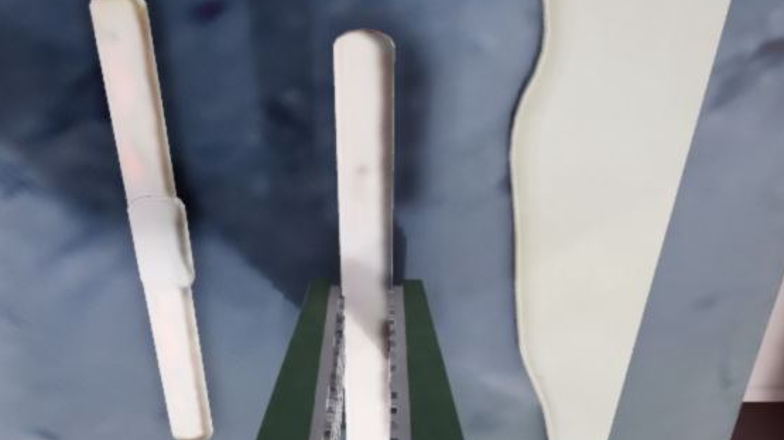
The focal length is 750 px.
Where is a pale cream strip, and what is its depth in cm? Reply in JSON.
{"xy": [579, 172], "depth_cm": 17.0}
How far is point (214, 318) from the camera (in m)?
0.192
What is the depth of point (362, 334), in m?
0.175
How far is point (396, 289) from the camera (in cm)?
16.8
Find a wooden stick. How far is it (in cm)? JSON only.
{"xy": [151, 220], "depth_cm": 17.4}
